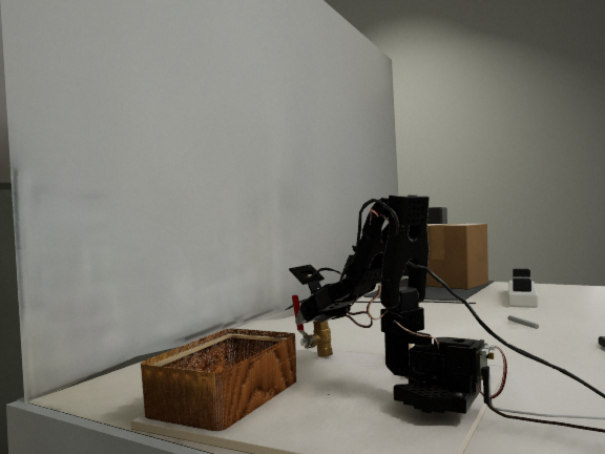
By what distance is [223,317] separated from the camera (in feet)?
3.893

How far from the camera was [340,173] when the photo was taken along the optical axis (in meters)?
1.869

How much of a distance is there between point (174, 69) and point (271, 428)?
75.8 cm

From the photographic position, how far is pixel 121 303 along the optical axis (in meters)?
0.915

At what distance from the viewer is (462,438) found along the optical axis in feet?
1.841

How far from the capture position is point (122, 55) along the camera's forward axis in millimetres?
941

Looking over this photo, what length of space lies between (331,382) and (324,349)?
0.123 metres

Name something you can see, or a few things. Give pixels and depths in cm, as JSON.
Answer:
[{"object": "brass ball valve", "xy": [324, 329], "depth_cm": 88.4}, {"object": "brown box", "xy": [230, 382], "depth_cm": 61.2}]

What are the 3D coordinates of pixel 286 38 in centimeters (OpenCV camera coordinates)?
(-4.7, -55.0, 152.7)

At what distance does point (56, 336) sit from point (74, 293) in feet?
0.231

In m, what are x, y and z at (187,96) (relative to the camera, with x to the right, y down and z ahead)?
(-0.242, -0.276, 1.104)

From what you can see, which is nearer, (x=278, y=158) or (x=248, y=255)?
(x=248, y=255)

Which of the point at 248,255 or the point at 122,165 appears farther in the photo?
the point at 248,255

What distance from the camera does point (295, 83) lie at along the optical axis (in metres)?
1.571

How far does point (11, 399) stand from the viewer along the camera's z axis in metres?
1.928

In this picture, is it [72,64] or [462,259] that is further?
[462,259]

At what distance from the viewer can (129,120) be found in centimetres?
95.1

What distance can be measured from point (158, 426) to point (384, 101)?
2.027m
